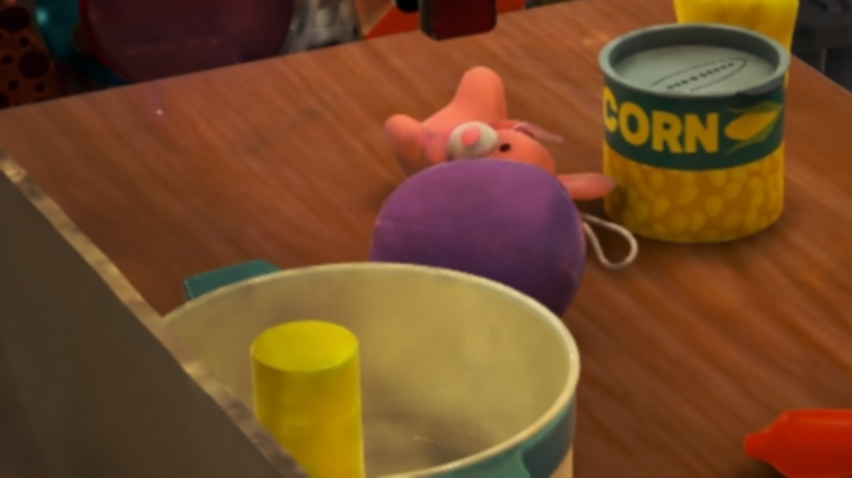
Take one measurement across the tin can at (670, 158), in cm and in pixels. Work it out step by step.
True span ≈ 6.2 cm
Endpoints: (603, 158), (783, 160)
Span in the image = √((783 − 603)² + (160 − 158)²) = 180 px
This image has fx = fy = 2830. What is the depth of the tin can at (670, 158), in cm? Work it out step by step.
Depth = focal length × true span / span in the image = 2830 × 6.2 / 180 = 97.5 cm
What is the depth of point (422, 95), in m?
1.09
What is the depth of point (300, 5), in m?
2.52
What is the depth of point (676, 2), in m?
1.07
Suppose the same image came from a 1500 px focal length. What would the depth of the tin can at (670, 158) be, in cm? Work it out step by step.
Depth = focal length × true span / span in the image = 1500 × 6.2 / 180 = 51.7 cm
